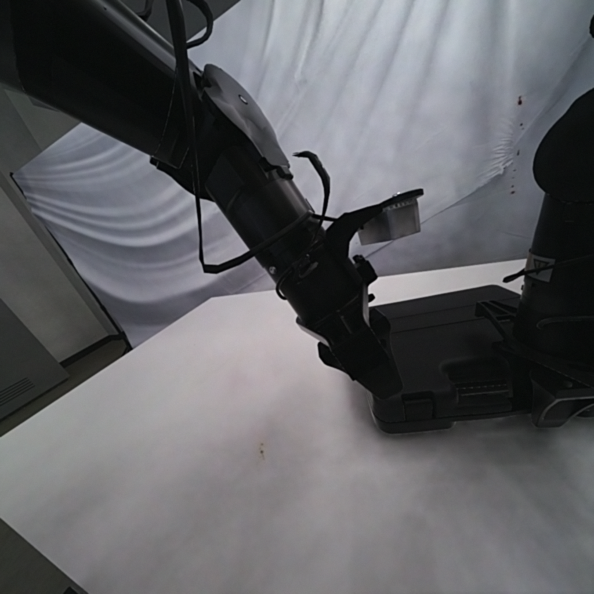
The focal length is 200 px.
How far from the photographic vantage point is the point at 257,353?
0.445 meters

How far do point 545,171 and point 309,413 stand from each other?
1.056 feet

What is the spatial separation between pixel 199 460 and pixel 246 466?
0.070 metres

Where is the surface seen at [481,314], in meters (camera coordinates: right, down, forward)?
(0.222, 0.021, 0.244)

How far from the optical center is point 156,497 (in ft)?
0.774

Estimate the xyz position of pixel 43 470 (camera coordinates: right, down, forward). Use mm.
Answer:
(-387, 265, 308)

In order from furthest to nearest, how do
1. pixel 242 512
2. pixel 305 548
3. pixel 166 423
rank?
1. pixel 166 423
2. pixel 242 512
3. pixel 305 548

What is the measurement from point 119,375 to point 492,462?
709 millimetres

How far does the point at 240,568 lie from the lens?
171 mm

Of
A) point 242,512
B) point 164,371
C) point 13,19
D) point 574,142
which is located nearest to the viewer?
point 13,19

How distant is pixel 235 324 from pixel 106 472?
0.373 metres

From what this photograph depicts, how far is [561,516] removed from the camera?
6.06 inches

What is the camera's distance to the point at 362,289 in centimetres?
13.5

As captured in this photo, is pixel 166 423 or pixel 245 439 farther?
pixel 166 423

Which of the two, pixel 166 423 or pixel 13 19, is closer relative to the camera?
pixel 13 19

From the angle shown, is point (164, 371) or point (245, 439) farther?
point (164, 371)

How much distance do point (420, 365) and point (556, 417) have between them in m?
0.111

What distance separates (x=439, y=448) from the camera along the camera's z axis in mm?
211

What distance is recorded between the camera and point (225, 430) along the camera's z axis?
11.51 inches

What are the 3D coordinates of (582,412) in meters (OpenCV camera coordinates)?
(0.275, 0.112, 0.195)

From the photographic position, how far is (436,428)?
0.705 feet

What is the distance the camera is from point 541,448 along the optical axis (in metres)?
0.191

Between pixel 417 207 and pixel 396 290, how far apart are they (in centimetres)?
45.6
